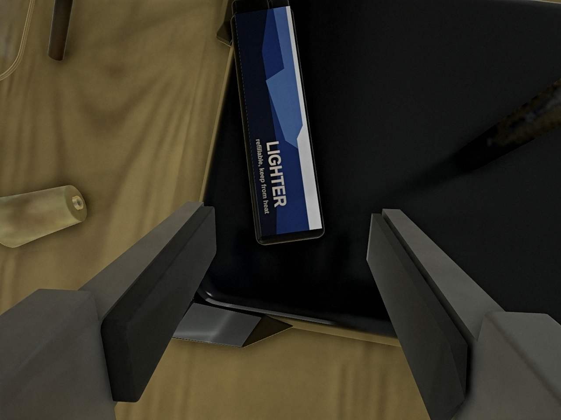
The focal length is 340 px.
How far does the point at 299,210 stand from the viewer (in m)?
0.10

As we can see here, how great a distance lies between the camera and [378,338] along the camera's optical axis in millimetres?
117

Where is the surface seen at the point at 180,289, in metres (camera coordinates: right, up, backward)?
(-0.017, -0.014, -0.060)

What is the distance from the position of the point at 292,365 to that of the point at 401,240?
0.09 metres

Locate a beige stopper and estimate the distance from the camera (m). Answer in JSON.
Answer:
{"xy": [31, 212], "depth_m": 0.125}

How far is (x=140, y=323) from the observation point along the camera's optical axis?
0.145 ft

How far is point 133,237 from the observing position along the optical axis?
0.14m

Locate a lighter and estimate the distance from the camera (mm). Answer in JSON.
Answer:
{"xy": [283, 131], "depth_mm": 109}

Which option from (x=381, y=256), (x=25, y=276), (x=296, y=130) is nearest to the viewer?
(x=381, y=256)

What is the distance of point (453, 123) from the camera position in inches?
4.66

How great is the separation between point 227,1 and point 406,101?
0.275 ft

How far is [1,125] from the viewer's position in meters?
0.15

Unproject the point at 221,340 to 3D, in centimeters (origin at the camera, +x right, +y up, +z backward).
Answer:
(-2.1, -4.7, -12.2)

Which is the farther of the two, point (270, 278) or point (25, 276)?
point (25, 276)

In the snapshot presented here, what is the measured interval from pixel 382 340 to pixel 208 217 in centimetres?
8.0

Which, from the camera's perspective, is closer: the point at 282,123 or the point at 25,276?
the point at 282,123

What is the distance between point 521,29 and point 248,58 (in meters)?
0.10

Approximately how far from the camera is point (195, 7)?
15.2cm

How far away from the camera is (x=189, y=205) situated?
81 millimetres
